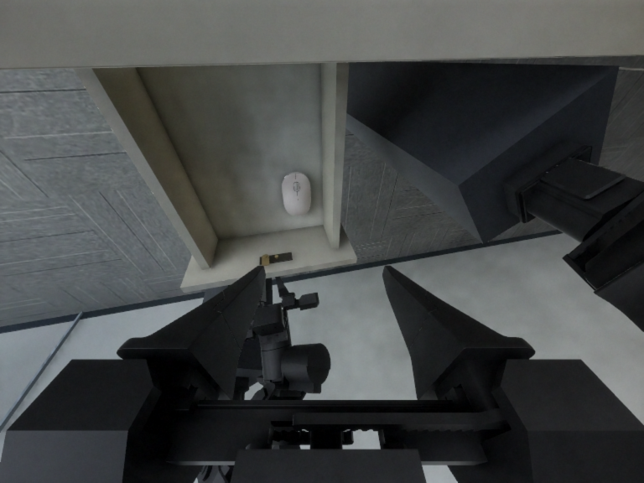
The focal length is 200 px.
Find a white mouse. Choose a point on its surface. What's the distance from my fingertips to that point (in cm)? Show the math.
Where the fingertips would meet: pixel (324, 269), depth ≈ 14.6 cm
White mouse: pixel (301, 189), depth ≈ 40.0 cm
Forward = object depth - fingertip depth = 40.0 - 14.6 = 25.4 cm
Right of the fingertips ≈ -4.2 cm
Down from the fingertips ≈ -12.3 cm
Distance = sqrt(forward^2 + right^2 + down^2) = sqrt(25.4^2 + (-4.2)^2 + (-12.3)^2) = 28.5 cm
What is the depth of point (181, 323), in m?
0.086
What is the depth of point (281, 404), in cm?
8.1
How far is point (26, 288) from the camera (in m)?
1.037
